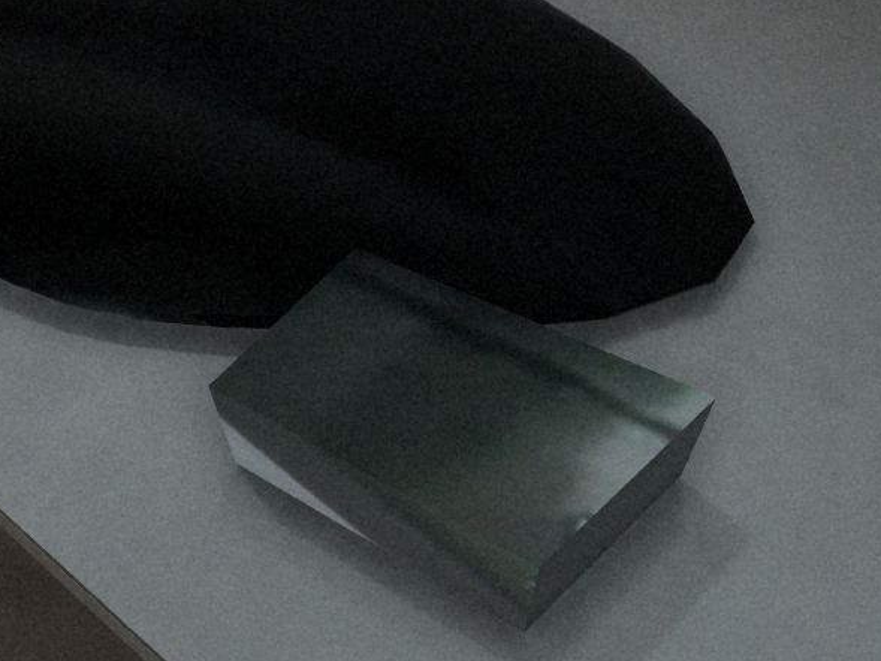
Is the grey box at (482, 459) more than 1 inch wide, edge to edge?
Yep.

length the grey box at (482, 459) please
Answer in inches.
2.7 inches.

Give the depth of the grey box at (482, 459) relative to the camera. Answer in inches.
4.6 inches.

